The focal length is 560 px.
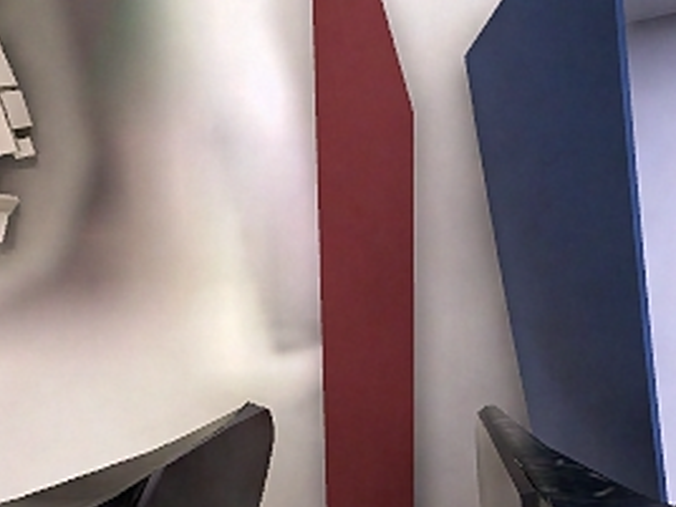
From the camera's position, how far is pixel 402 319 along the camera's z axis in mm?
169

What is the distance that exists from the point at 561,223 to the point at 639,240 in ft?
0.085

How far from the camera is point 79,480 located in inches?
3.48

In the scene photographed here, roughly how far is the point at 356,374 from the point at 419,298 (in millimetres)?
30

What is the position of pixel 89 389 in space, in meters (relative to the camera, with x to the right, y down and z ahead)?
(-0.074, 0.041, 0.193)

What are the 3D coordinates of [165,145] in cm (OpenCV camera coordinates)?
(-4.9, -3.3, 17.4)

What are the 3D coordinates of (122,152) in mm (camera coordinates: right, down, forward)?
(-61, -31, 176)

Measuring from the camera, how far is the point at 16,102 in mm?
172

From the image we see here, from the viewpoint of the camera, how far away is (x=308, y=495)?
0.625ft

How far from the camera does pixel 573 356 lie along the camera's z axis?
129mm

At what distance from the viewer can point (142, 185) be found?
177 mm

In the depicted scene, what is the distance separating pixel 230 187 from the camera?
0.173 metres

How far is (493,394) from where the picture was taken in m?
0.175

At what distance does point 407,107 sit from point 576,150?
0.198 ft

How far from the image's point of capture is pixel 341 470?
18.1 cm
